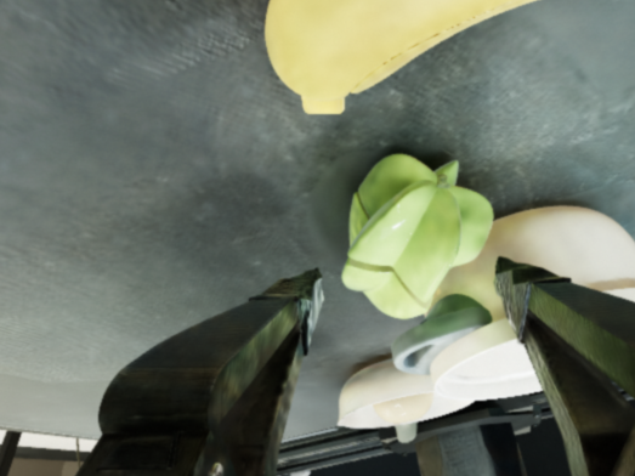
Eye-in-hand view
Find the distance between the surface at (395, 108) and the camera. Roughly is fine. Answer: 12cm
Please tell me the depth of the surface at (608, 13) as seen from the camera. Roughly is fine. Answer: 9cm
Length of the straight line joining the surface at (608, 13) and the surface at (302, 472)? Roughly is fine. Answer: 76cm
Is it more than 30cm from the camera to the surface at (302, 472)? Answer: Yep
